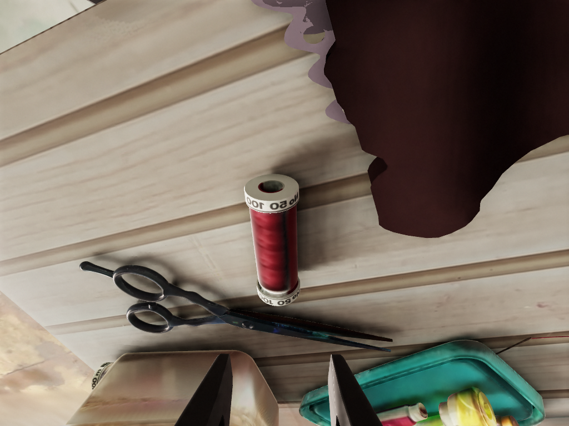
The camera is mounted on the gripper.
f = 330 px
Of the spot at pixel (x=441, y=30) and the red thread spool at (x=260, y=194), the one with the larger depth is the red thread spool at (x=260, y=194).
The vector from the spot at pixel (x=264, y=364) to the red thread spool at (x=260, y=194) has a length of 6 in.
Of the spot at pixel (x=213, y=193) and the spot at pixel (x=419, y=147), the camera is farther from the spot at pixel (x=213, y=193).
